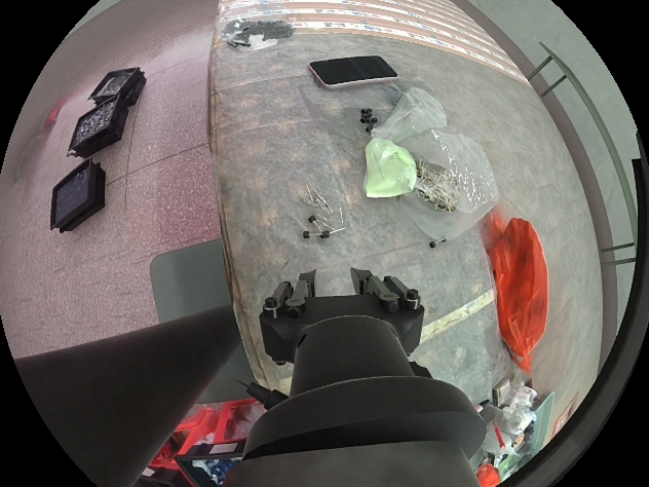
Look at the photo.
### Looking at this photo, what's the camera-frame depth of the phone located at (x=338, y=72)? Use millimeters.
Its depth is about 318mm.

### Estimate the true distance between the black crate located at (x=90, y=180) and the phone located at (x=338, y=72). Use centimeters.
Roughly 141.1cm.

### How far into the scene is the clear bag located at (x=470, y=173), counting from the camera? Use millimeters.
It's 208mm away.

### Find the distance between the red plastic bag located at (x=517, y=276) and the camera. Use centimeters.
That's 27.7cm.

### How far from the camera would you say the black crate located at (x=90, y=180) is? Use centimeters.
Roughly 77.1cm from the viewpoint.

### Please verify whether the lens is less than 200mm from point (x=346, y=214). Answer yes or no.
No.

